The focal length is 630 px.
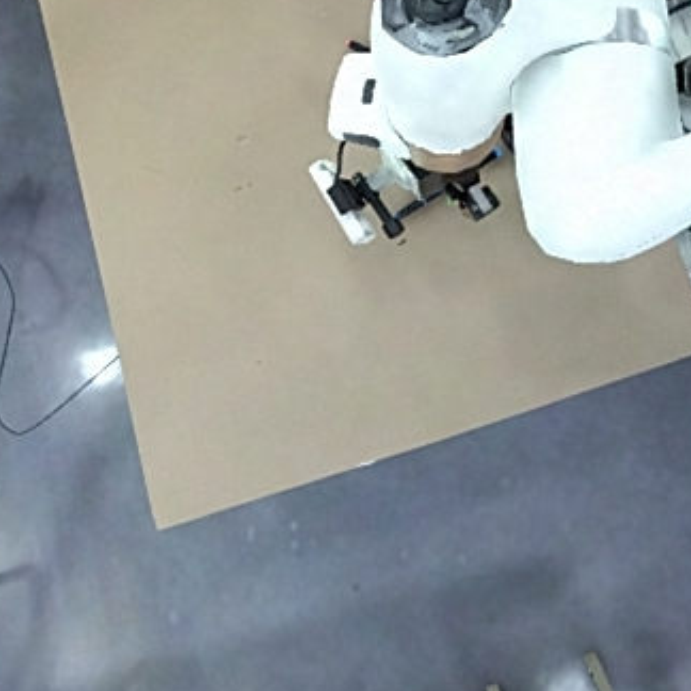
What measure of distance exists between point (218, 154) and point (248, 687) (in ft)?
4.355

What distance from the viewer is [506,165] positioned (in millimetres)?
646

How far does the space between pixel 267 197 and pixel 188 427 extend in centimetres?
25.5

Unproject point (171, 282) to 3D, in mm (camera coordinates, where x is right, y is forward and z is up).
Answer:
(-183, 706, 80)

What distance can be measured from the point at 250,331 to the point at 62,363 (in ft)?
3.840

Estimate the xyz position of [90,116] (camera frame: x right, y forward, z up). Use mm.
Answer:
(-287, 724, 273)

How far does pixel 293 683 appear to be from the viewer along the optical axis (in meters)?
1.602

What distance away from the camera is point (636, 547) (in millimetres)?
1475

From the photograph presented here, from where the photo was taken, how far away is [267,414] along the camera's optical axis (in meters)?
0.688

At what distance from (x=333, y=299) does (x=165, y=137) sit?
0.268 meters

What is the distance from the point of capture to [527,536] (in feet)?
4.969

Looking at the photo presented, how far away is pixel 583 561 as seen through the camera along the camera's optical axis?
4.904 ft

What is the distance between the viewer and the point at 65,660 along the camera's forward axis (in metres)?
1.688

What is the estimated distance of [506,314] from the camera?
2.122 feet

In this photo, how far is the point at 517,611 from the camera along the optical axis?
152.0 cm

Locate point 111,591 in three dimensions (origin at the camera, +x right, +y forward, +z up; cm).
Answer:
(-52.7, 167.2, -53.5)
